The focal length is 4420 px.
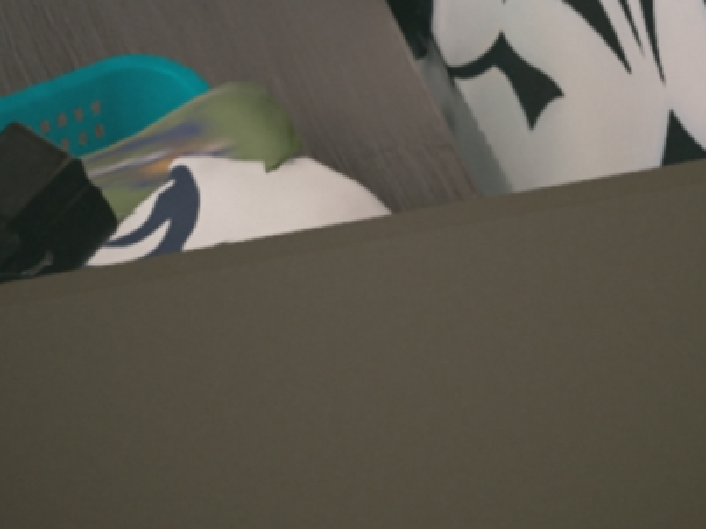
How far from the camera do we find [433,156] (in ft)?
8.27

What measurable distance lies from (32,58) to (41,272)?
0.63 m

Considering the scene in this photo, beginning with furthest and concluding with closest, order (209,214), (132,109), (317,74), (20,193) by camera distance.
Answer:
1. (317,74)
2. (132,109)
3. (209,214)
4. (20,193)

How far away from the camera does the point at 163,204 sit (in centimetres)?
228.6

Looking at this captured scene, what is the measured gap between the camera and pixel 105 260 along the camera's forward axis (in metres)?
2.27

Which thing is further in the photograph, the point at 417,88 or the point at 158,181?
the point at 417,88

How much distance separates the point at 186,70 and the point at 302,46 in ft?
0.65

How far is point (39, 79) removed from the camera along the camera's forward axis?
8.377 feet

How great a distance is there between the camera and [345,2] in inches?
103.13

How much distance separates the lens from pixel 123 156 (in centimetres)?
233.5

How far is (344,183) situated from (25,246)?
34.9 centimetres

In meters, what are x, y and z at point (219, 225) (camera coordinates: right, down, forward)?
(-0.068, -0.020, 2.255)

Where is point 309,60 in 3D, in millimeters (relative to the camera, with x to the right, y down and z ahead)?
(-26, -119, 2578)

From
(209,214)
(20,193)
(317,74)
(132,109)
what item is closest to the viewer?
(20,193)

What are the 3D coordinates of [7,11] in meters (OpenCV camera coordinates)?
(-0.203, -0.149, 2.599)

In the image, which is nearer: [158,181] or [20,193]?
[20,193]

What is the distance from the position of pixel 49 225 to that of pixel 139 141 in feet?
1.28

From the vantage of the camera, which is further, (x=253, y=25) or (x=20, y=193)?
(x=253, y=25)

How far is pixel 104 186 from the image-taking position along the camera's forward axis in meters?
2.32

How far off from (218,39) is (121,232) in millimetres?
325

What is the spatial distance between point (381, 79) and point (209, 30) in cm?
10.8

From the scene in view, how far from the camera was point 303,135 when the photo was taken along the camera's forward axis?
8.290 feet

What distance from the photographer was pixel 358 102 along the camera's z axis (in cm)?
255.1
